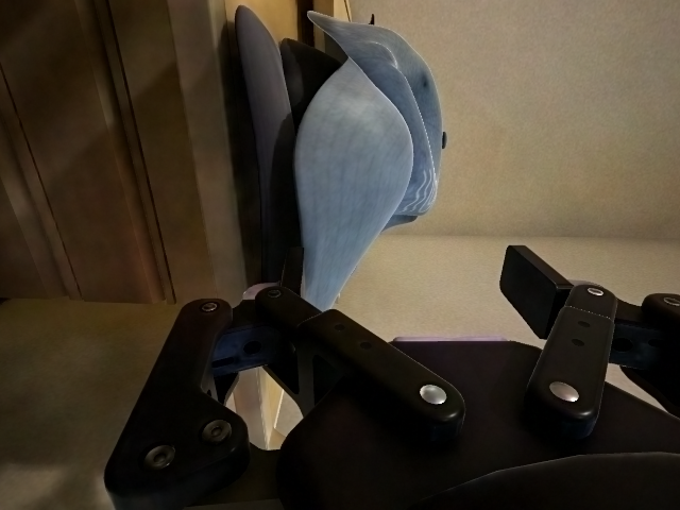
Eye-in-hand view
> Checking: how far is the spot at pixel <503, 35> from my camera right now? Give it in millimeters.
838mm
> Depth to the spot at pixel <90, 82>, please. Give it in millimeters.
382mm
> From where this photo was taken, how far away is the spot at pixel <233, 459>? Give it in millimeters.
65mm
